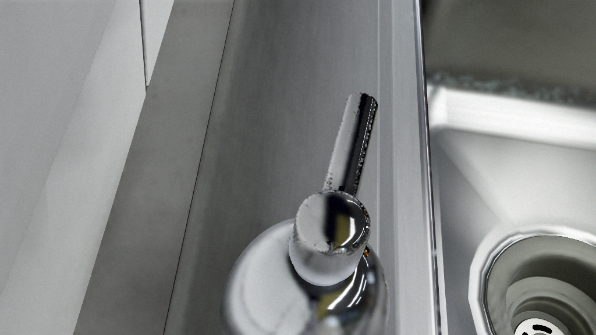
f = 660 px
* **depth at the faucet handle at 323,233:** 182 millimeters
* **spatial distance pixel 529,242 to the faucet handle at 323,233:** 298 millimeters
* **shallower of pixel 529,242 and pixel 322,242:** pixel 322,242
